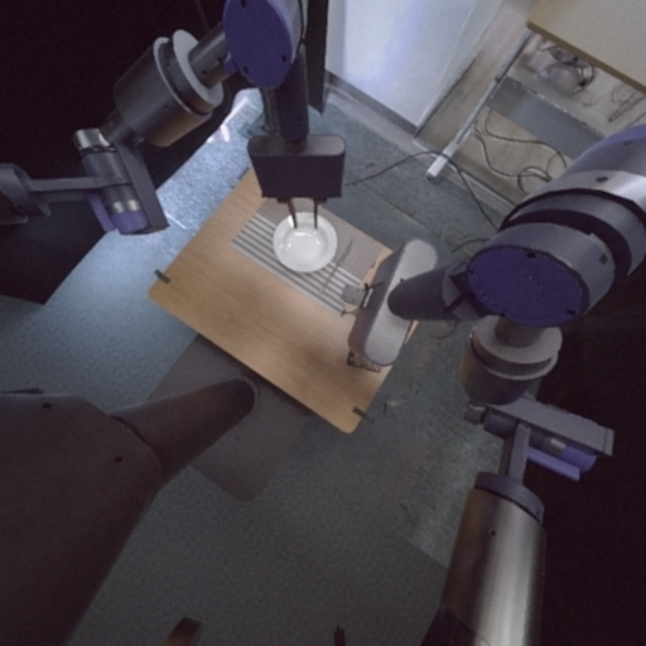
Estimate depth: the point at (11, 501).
16.2 centimeters
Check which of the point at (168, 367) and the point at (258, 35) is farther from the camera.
the point at (168, 367)
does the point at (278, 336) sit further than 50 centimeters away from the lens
yep
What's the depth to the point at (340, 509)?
120.4 centimeters
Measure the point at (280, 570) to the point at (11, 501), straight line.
152.0 centimeters
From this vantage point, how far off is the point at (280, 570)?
114.7 centimeters
